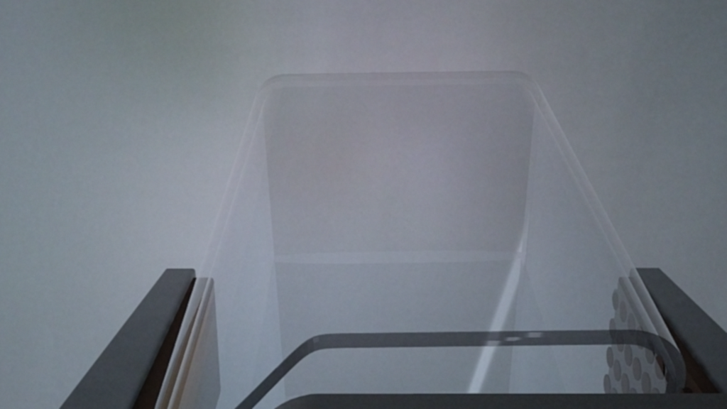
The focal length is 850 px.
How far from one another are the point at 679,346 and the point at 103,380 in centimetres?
7.0

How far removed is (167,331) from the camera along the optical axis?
0.111 m

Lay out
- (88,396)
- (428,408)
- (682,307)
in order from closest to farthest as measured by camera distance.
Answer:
(428,408)
(88,396)
(682,307)

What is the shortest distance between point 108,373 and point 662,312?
7.2 cm

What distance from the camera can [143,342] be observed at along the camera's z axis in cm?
10.7

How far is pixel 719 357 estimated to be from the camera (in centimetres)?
10.3

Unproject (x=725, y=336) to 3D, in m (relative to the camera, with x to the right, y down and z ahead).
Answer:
(0.046, 0.017, 0.108)

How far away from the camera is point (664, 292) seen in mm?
121

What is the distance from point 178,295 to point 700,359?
0.069 meters

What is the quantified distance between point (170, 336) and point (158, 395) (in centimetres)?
1.4

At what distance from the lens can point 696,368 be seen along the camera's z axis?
0.102 m

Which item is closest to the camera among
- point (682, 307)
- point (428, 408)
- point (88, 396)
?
point (428, 408)

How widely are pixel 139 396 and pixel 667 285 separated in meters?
0.074

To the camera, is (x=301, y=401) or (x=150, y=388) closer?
(x=301, y=401)

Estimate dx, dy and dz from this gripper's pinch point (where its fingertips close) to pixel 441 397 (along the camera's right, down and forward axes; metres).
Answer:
(-0.005, -0.011, -0.107)

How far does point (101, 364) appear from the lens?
0.333ft

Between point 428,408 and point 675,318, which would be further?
point 675,318

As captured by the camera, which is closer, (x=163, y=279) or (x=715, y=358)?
(x=715, y=358)

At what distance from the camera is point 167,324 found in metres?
0.112

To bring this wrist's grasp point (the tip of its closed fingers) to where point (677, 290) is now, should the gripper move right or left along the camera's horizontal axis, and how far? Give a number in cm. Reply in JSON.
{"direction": "right", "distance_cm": 3.7}

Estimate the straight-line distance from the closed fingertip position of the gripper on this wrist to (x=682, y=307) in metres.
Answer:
0.042

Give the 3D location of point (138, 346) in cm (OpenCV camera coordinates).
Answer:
(-2.8, 1.8, 10.6)

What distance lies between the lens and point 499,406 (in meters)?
0.028

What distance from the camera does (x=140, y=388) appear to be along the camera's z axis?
0.321 feet

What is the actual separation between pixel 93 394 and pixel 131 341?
1.3 cm

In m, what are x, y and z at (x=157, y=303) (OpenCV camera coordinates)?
(-0.028, 0.014, 0.117)
